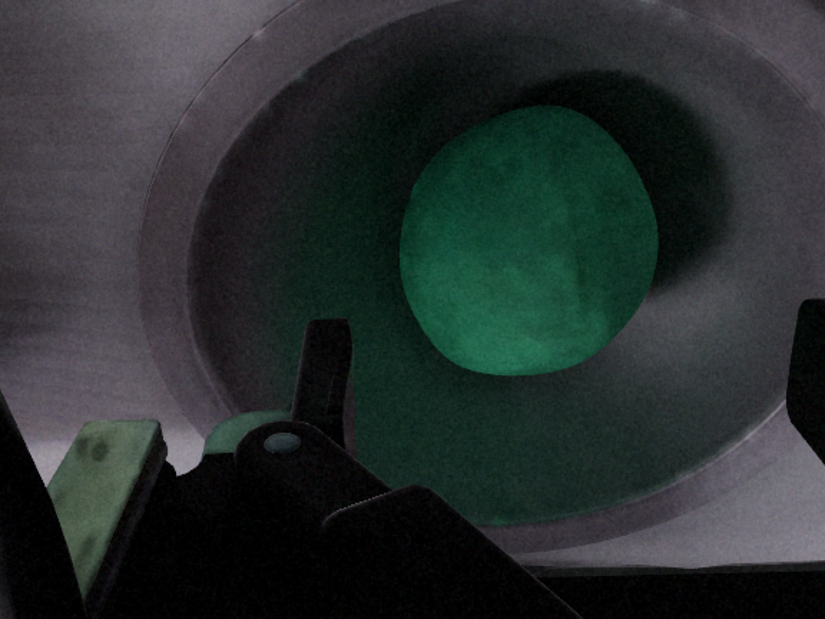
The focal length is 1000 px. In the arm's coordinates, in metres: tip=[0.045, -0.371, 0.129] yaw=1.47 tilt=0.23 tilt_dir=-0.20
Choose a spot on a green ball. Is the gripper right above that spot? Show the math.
Green ball: at (539, 235)
Going straight down, the gripper lands at: (517, 147)
Offset right in the image ~ 0.004 m
Offset up in the image ~ -0.013 m
Image right, in the arm's axes = (cos(yaw), sin(yaw)) = (cos(1.47), sin(1.47)) = (0.101, 0.995)
Image up, in the arm's axes = (-sin(yaw), cos(yaw)) = (-0.995, 0.101)
Move = offset right * image right + offset up * image up = 0.004 * (0.101, 0.995) + (-0.013) * (-0.995, 0.101) = (0.013, 0.003) m
Goal = tip + move = (0.045, -0.371) + (0.013, 0.003) = (0.058, -0.368) m
Length of the move = sqrt(0.013**2 + 0.003**2) = 0.013 m
Lined up (within 0.02 m)? 0.013 < 0.02, so yes
